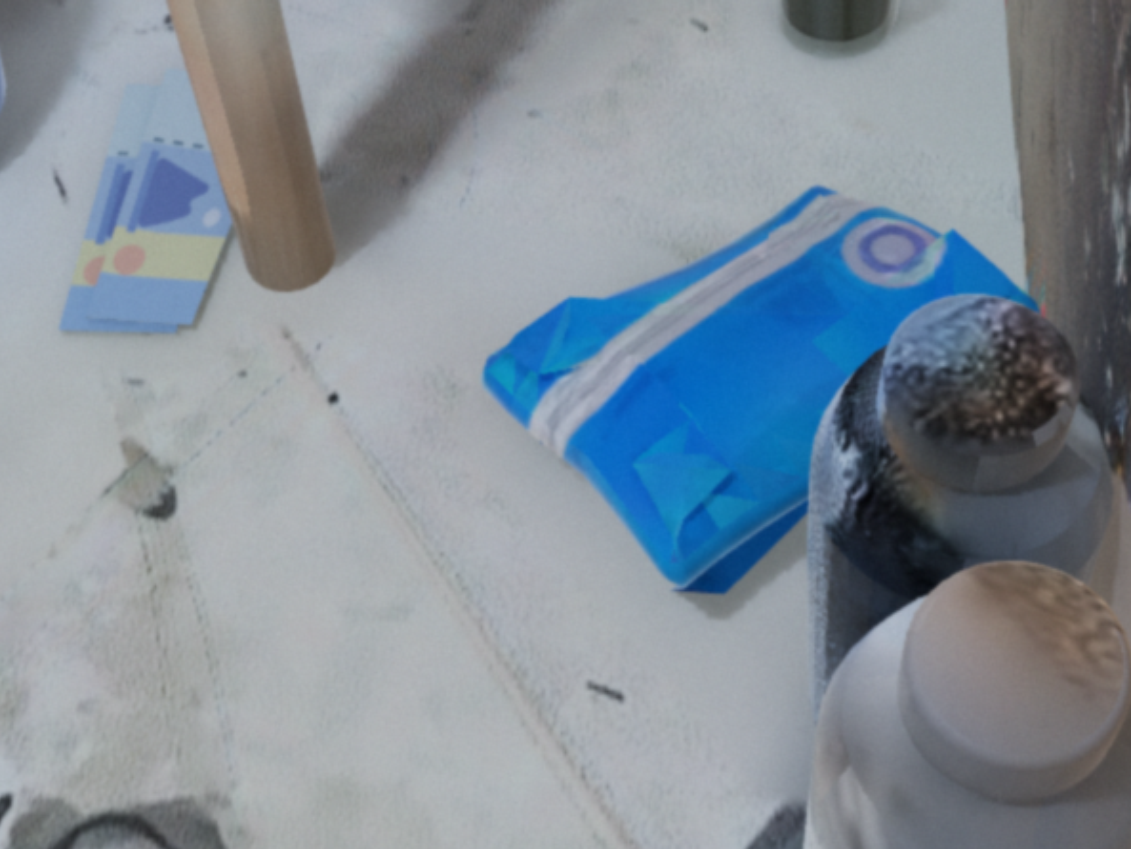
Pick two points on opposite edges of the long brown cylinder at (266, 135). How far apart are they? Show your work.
Actual size: about 3.8 cm
Endpoints: (211, 152), (307, 123)
Size in the image = sqrt((307 - 211)^2 + (152 - 123)^2) = 100 px
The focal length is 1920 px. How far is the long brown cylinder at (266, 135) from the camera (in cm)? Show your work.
Depth = focal length * actual size / size in the image = 1920 * 3.8 / 100 = 73.0 cm
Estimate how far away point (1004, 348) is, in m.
0.52
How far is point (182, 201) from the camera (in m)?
0.82
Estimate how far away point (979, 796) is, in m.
0.44
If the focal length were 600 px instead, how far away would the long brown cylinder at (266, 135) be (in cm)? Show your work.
Depth = focal length * actual size / size in the image = 600 * 3.8 / 100 = 22.8 cm
